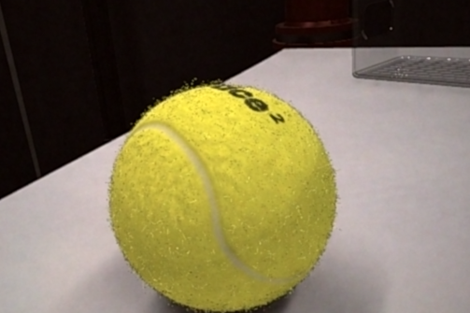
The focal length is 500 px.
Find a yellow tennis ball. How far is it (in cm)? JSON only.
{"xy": [242, 217], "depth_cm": 11.5}
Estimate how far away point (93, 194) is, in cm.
24.9
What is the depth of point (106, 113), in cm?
166.1
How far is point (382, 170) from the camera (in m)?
0.25
